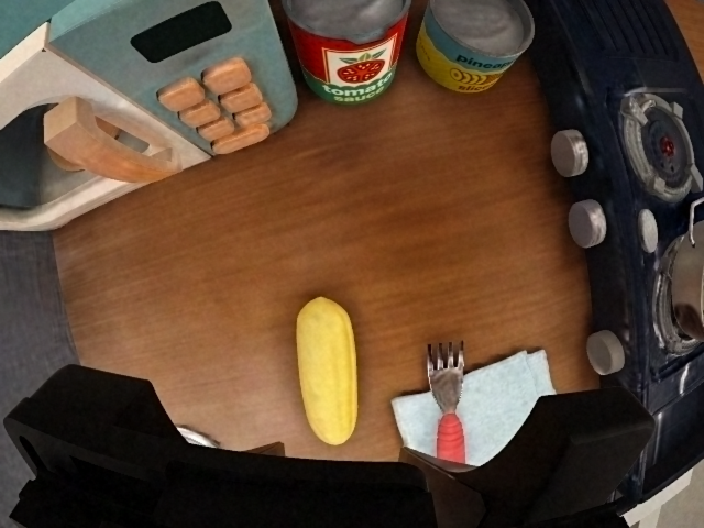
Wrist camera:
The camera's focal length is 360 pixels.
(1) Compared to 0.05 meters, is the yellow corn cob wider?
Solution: no
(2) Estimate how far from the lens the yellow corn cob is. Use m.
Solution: 0.191 meters, roughly.
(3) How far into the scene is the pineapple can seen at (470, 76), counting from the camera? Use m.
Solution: It's roughly 0.189 meters from the lens.
